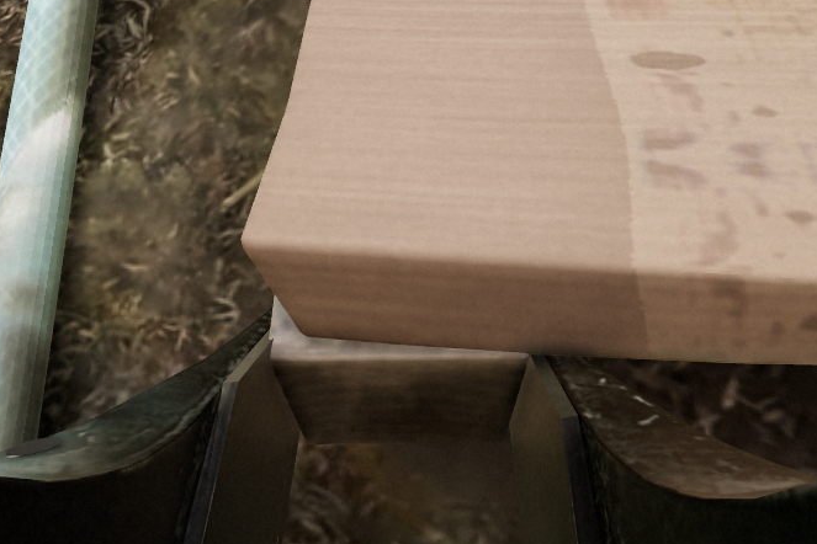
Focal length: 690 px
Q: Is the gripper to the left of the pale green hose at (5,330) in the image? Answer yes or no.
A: No.
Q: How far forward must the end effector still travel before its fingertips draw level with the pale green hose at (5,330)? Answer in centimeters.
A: 2.8 cm.
